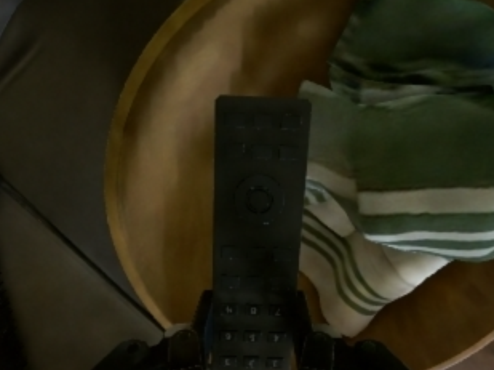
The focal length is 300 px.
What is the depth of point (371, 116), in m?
0.18
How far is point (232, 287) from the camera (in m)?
0.15
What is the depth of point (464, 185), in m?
0.15
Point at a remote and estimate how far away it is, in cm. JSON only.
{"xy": [250, 338], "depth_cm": 15.7}
